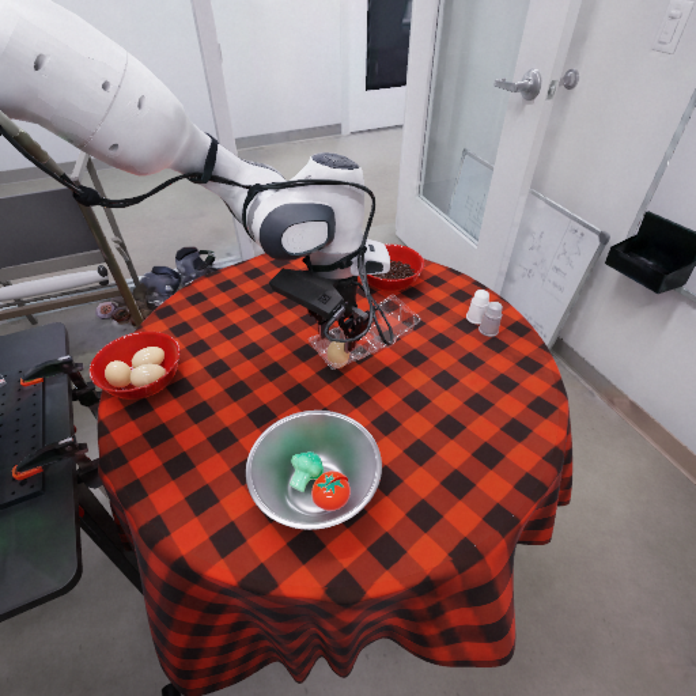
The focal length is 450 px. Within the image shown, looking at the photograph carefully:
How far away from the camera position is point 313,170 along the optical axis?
620 millimetres

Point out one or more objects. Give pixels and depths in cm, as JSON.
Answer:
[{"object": "white container", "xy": [479, 305], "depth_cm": 98.6}, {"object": "green broccoli toy", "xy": [307, 471], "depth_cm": 69.9}, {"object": "egg", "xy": [120, 377], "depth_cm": 84.0}, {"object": "red tomato toy", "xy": [332, 491], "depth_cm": 66.7}, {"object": "red bowl", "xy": [413, 260], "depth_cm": 114.2}]

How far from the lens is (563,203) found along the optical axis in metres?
1.738

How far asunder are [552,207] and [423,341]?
114.0 centimetres

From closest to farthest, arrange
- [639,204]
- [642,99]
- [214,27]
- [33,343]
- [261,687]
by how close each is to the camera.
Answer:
[33,343], [261,687], [642,99], [639,204], [214,27]

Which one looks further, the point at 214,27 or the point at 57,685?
the point at 214,27

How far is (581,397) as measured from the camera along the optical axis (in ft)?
5.977

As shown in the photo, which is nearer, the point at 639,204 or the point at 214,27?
the point at 639,204

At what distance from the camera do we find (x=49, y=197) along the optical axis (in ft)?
4.809

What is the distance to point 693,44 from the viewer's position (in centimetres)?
120.2

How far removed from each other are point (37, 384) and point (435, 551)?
766mm

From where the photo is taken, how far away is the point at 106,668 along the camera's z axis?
116.8 centimetres

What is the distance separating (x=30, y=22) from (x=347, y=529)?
67.3 cm

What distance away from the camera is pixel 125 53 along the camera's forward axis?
0.446 metres

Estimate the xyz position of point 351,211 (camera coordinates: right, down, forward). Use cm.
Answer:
(0.5, -19.7, 65.5)

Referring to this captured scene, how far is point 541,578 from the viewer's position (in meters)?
1.323

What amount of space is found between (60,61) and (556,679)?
1.535 meters

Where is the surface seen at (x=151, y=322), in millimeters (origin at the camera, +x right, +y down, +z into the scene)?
(-443, -57, 1023)
